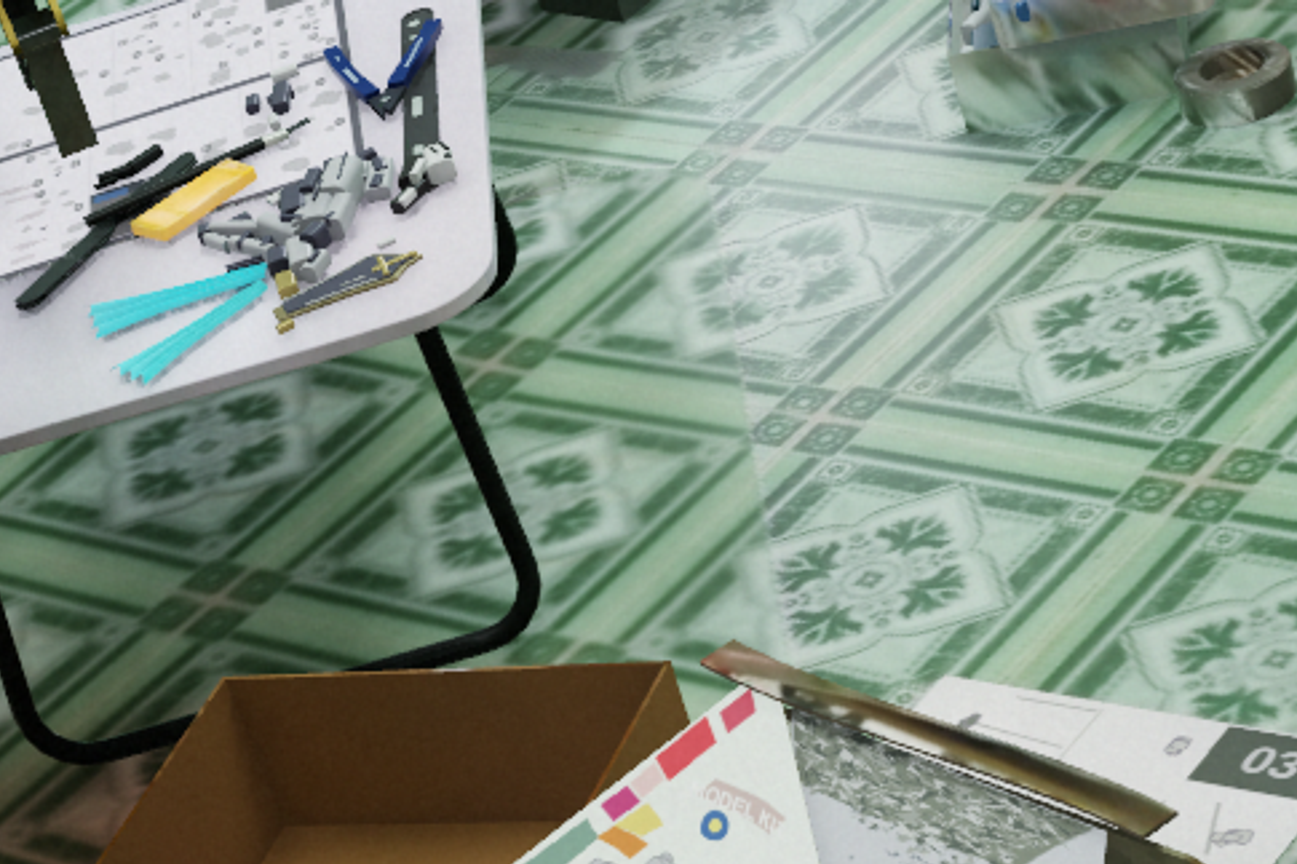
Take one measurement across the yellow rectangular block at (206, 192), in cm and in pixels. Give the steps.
Real span ≈ 8.6 cm
Endpoints: (143, 235), (247, 165)
Span in the image = √((247 − 143)² + (235 − 165)²) = 125 px
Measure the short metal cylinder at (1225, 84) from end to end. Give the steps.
Real span ≈ 8.4 cm
Endpoints: (1177, 94), (1293, 71)
Span in the image = √((1293 − 1177)² + (94 − 71)²) = 118 px
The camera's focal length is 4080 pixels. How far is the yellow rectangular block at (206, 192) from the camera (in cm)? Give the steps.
Distance from the camera = focal length × real span ÷ span in the image = 4080 × 8.6 ÷ 125 = 280.7 cm
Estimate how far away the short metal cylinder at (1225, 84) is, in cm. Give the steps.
Distance from the camera = focal length × real span ÷ span in the image = 4080 × 8.4 ÷ 118 = 290.4 cm
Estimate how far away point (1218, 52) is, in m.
2.977
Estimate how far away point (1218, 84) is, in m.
2.936
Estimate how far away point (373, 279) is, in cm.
248.5
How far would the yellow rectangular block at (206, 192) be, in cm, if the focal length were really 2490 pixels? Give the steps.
Distance from the camera = focal length × real span ÷ span in the image = 2490 × 8.6 ÷ 125 = 171.3 cm
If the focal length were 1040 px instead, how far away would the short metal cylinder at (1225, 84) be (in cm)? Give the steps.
Distance from the camera = focal length × real span ÷ span in the image = 1040 × 8.4 ÷ 118 = 74.0 cm
